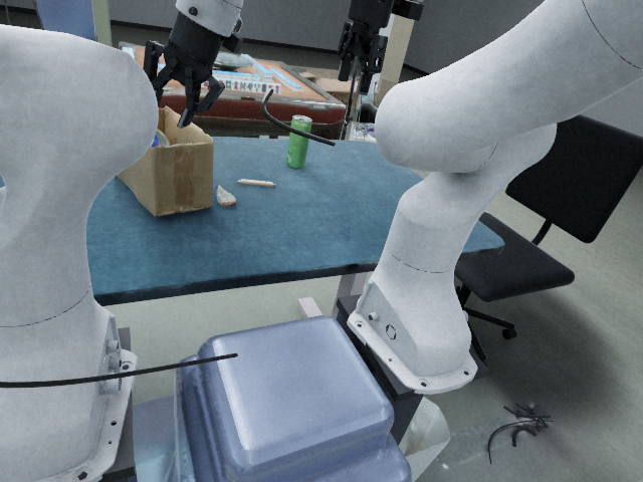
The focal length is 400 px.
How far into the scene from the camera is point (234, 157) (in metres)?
1.177

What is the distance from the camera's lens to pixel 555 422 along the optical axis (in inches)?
59.70

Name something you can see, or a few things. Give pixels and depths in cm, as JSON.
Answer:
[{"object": "green can", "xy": [299, 146], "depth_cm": 113.8}]

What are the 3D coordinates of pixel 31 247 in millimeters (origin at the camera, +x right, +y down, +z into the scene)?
(-246, 6, 340)

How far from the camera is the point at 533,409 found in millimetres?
1551

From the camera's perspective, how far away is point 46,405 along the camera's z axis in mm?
379

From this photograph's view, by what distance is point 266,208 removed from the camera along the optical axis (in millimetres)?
955

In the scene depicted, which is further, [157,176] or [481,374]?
[157,176]

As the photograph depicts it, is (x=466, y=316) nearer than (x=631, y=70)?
No

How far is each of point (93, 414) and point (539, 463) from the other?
1474 mm

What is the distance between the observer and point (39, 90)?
0.928ft

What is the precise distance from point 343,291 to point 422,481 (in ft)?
2.094

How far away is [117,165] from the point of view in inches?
13.43

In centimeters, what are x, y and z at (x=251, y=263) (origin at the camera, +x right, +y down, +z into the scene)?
(-13.3, 4.3, 76.4)

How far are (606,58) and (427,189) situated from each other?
263 millimetres

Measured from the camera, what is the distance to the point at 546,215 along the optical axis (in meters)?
1.669

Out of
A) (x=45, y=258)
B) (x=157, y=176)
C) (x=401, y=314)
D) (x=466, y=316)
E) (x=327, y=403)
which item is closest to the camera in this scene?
(x=45, y=258)

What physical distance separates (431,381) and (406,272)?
16.0cm
